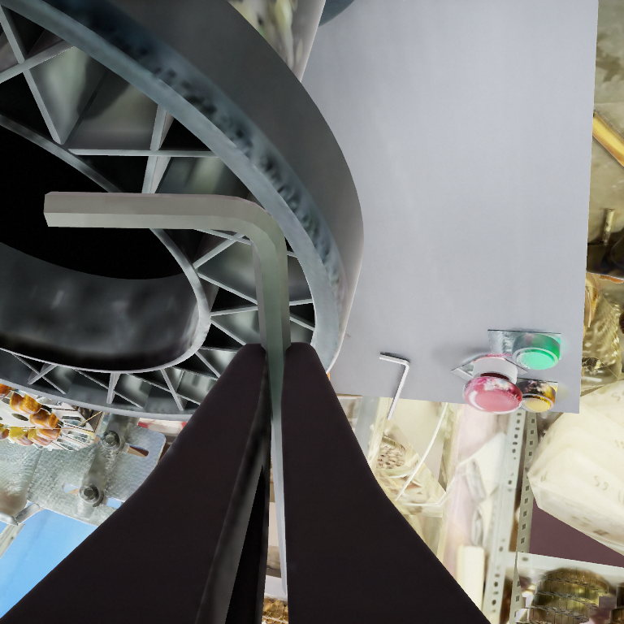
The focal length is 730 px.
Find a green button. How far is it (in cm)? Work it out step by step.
Pixel: (533, 357)
Edges: (516, 359), (553, 359)
Size in pixels = 553 - 516 = 37 px
True size ≈ 2.3 cm
Distance from the camera = focal length * true size / size in pixels = 730 * 2.3 / 37 = 45.4 cm
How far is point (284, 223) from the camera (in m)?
0.123
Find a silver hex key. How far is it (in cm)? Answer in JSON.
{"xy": [406, 364], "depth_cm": 51.6}
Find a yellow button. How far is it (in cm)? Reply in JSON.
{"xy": [541, 402], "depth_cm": 50.1}
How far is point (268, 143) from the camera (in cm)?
11.5
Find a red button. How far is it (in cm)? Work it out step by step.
Pixel: (493, 400)
Edges: (462, 393), (522, 393)
Size in pixels = 522 - 462 = 60 px
True size ≈ 3.9 cm
Distance from the camera = focal length * true size / size in pixels = 730 * 3.9 / 60 = 47.5 cm
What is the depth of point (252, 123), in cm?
11.2
